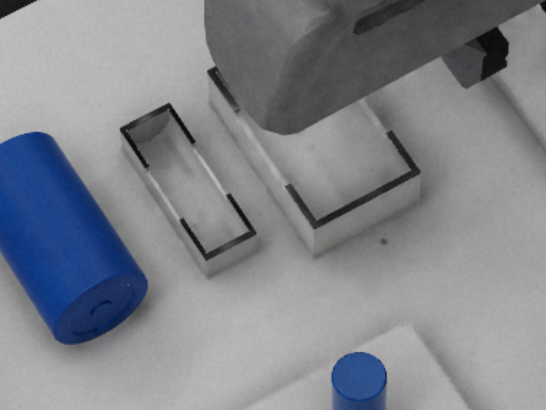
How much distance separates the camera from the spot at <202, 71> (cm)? 108.4
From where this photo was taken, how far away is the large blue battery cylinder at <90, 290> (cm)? 101.2
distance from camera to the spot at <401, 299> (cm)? 104.4
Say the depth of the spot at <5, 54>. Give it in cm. 108.9
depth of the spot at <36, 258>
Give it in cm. 102.0
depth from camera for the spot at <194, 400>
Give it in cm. 102.9
